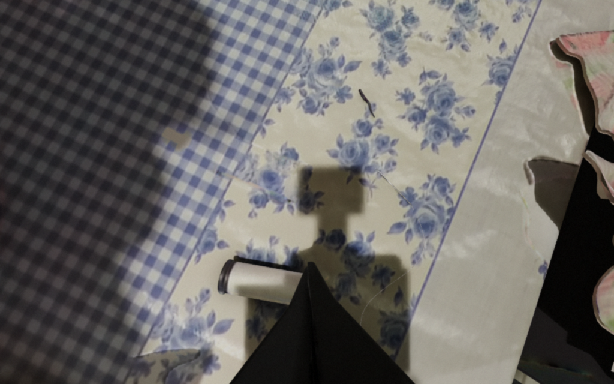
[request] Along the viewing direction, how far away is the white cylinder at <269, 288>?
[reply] 5.0 inches
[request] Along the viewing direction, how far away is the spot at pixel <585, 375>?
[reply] 6.4 inches
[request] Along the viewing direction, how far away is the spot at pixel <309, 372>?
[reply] 1.8 inches
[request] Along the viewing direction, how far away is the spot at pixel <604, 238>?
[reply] 7.2 inches
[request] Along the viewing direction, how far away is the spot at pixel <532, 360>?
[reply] 7.3 inches
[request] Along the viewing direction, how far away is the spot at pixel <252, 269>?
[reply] 5.2 inches
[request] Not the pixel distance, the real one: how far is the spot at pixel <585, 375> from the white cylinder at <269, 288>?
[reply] 9.7 inches
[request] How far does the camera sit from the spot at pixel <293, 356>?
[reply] 2.0 inches
